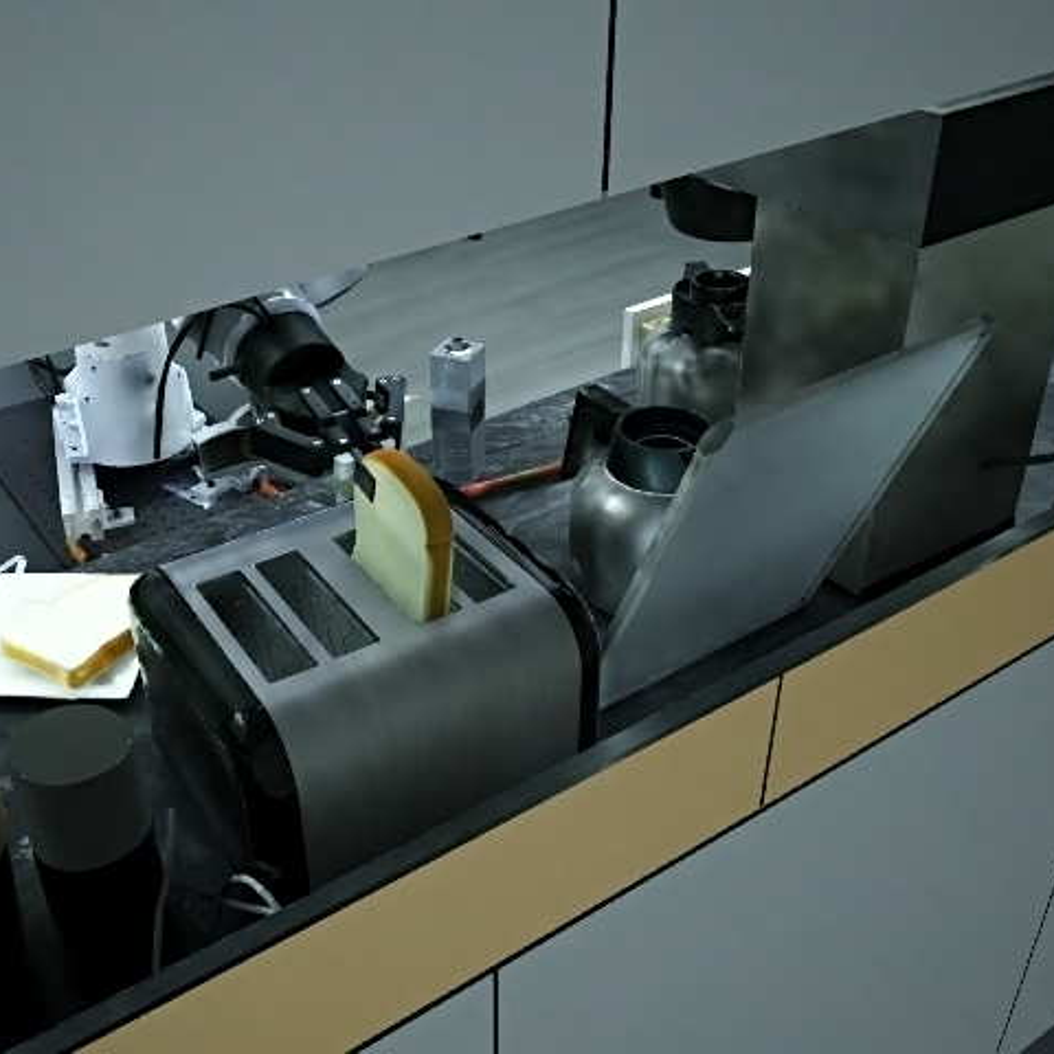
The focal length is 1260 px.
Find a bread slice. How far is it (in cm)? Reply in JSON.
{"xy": [398, 514], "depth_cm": 86.0}
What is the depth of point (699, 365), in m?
1.326
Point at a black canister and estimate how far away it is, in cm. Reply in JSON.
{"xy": [80, 811], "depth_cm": 78.2}
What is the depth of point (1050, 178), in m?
1.035
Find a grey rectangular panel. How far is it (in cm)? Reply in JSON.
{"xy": [747, 565], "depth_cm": 99.5}
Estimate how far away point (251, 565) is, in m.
0.936
